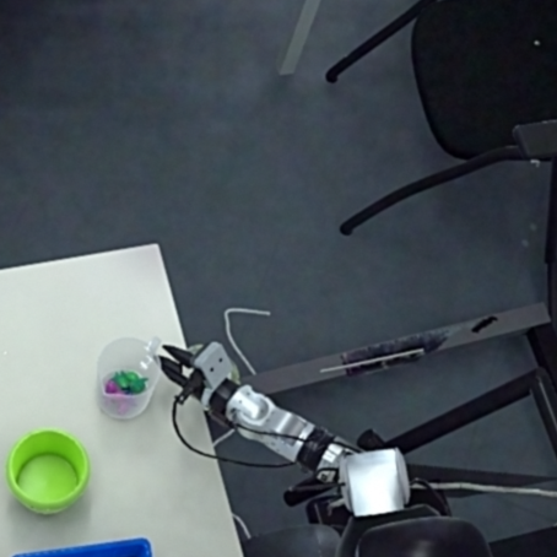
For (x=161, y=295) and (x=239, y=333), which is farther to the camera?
(x=239, y=333)

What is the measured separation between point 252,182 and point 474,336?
0.681m

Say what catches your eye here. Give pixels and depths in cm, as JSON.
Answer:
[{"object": "clear container", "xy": [140, 351], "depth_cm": 158.9}, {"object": "green bucket", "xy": [47, 458], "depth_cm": 156.6}]

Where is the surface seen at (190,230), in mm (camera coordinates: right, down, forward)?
(-217, -120, 2652)

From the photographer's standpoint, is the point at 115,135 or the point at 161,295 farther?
the point at 115,135

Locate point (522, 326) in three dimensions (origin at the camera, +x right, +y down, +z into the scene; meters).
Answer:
(0.579, 0.117, 2.592)

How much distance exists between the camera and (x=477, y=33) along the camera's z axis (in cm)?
253.8

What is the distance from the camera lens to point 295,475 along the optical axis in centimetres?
243.6

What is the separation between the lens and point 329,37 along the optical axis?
2.998 metres

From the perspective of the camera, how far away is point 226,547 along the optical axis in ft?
5.146

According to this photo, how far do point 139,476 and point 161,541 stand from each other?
104 millimetres

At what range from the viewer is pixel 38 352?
1636mm

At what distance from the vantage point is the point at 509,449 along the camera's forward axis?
8.464ft

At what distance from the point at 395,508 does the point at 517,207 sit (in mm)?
1758

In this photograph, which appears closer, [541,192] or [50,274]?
[50,274]

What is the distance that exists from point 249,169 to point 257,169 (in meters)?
0.019

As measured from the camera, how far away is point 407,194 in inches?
100.46

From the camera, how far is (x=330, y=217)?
2752 millimetres
